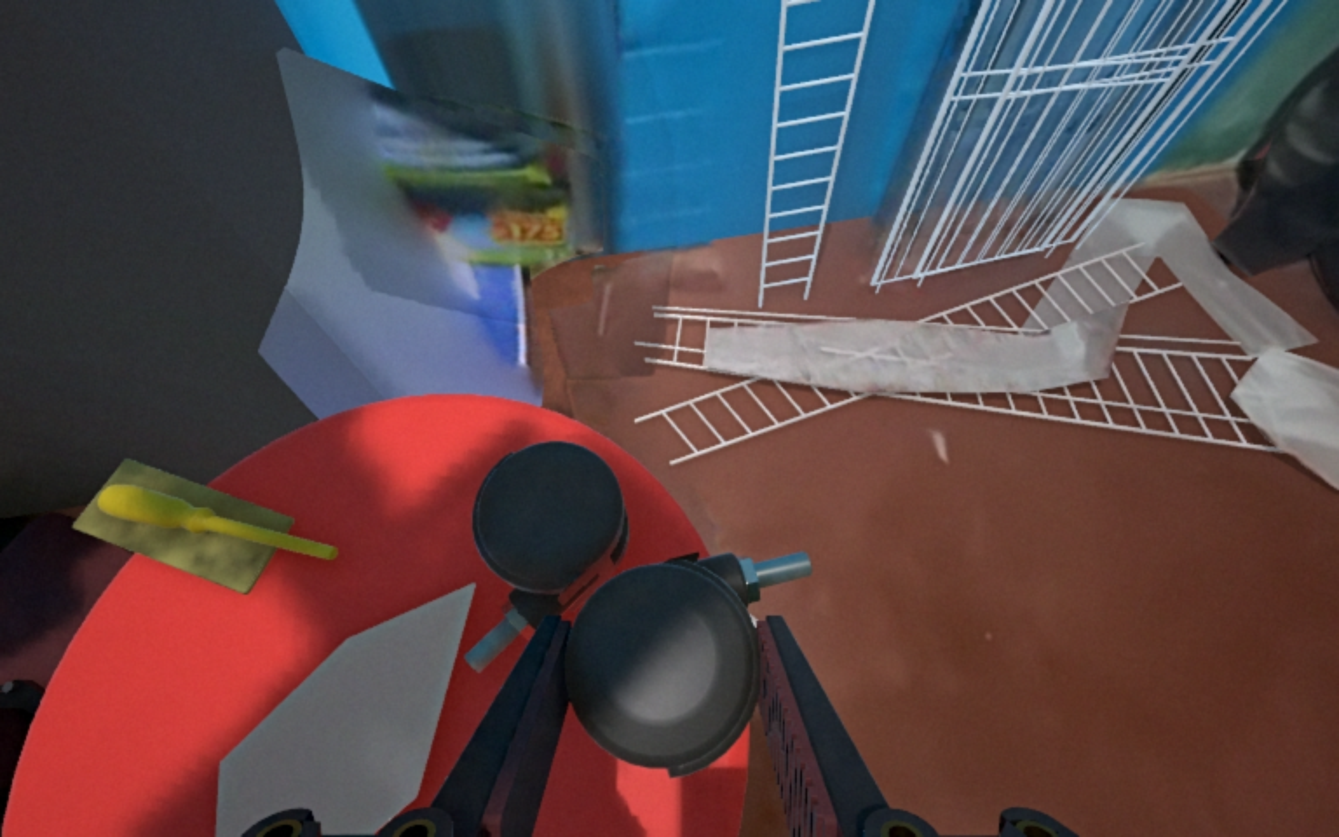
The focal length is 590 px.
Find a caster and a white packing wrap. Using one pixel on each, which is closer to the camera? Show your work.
Caster: at (630, 673), depth ≈ 14.7 cm
White packing wrap: at (1247, 319), depth ≈ 81.5 cm
Compare the depths: 14.7 < 81.5
Closer: caster
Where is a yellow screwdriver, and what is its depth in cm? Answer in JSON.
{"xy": [138, 497], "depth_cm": 23.1}
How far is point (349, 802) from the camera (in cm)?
19.2
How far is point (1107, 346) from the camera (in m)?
0.77
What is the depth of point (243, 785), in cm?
19.4
